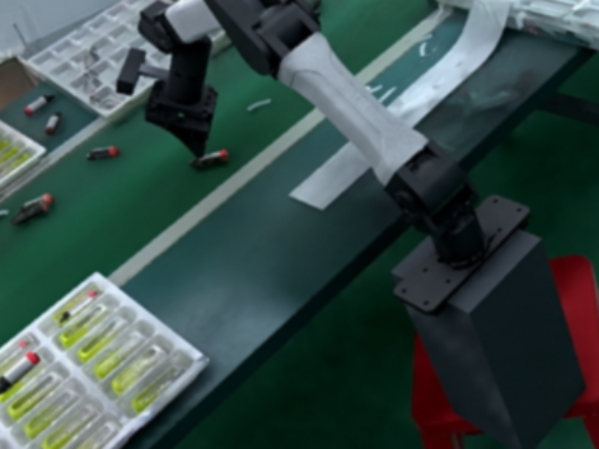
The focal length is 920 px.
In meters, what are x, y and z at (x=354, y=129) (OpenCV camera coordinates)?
(0.067, -0.115, 1.104)

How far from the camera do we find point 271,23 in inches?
43.87

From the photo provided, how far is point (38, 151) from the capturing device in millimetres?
1753

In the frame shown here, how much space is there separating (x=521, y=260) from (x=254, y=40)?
0.42 m

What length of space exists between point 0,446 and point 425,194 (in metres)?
0.62

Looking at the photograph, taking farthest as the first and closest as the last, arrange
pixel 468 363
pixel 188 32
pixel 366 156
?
pixel 188 32, pixel 468 363, pixel 366 156

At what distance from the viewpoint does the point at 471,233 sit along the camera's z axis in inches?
43.70

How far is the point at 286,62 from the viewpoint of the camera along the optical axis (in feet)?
3.63

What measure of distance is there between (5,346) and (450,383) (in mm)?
629

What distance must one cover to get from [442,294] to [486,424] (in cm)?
28.4

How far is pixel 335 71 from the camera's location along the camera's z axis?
3.637 ft

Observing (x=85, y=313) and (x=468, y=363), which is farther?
(x=85, y=313)

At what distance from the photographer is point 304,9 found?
3.694 ft

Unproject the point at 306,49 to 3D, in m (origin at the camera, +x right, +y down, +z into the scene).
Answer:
(0.009, -0.213, 1.113)

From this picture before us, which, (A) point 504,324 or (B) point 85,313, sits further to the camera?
(B) point 85,313

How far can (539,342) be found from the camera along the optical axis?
1201 millimetres

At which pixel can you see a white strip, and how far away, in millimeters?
[442,82], 1460 millimeters

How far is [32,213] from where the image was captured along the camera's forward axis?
162.2 centimetres
